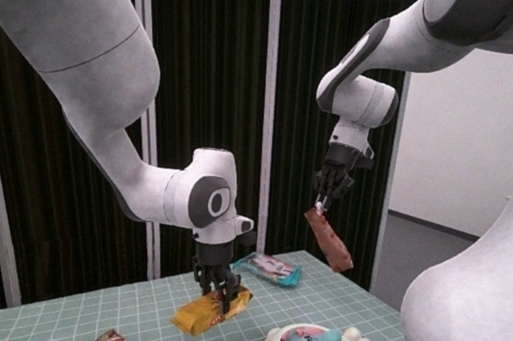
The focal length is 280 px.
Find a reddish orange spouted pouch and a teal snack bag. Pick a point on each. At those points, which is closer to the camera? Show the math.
Reddish orange spouted pouch: at (340, 255), depth ~ 73.3 cm
Teal snack bag: at (258, 263), depth ~ 98.7 cm
Depths: 73.3 < 98.7
Closer: reddish orange spouted pouch
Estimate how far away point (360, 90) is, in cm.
61.6
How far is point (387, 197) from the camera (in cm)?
127.5
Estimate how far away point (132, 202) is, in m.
0.458
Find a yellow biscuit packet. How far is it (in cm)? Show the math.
Location: (194, 313)
Edge pixels: (205, 294), (219, 323)
Span in the image = sqrt((219 - 205)**2 + (323 - 294)**2) = 32 px
Actual span ~ 6.7 cm
Depth = focal length * actual span / span in the image = 280 * 6.7 / 32 = 58.6 cm
